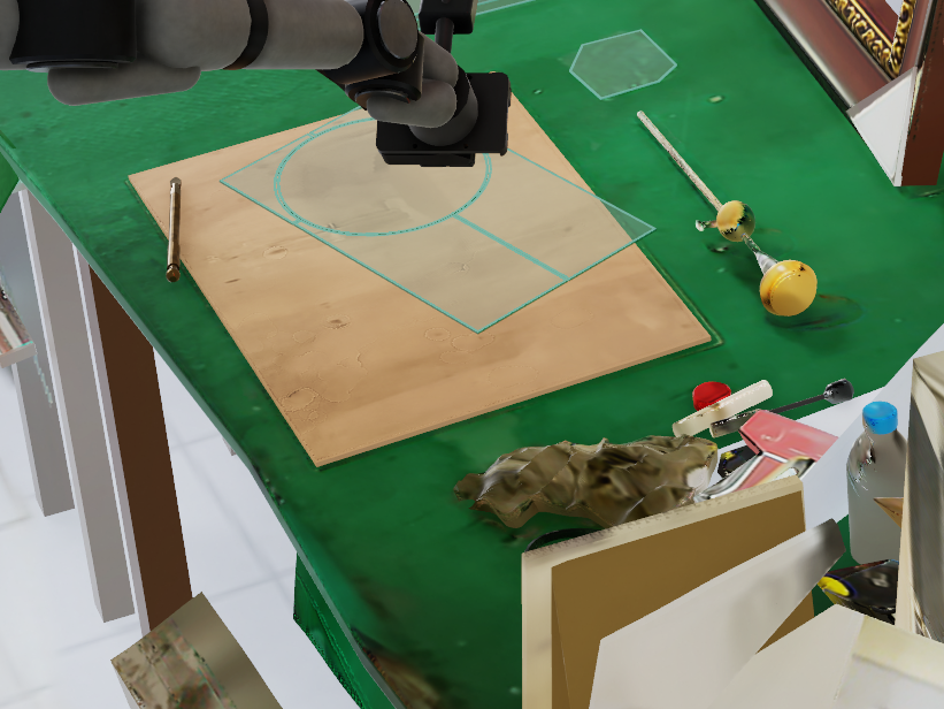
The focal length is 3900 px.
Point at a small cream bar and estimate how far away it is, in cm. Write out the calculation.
Position in the image: (765, 390)
Edges: (673, 433), (770, 386)
Span in the image = √((770 - 673)² + (433 - 386)²) = 108 px
Actual span ≈ 8.9 cm
Distance from the camera = focal length × actual span / span in the image = 3900 × 8.9 / 108 = 321.4 cm
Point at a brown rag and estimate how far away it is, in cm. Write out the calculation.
Position in the image: (626, 490)
Edges: (454, 490), (711, 477)
Span in the image = √((711 - 454)² + (490 - 477)²) = 257 px
Actual span ≈ 19.8 cm
Distance from the camera = focal length × actual span / span in the image = 3900 × 19.8 / 257 = 300.5 cm
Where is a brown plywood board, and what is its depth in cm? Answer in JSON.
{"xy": [400, 378], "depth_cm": 310.3}
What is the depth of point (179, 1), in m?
2.677
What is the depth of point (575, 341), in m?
3.129
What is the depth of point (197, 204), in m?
3.325
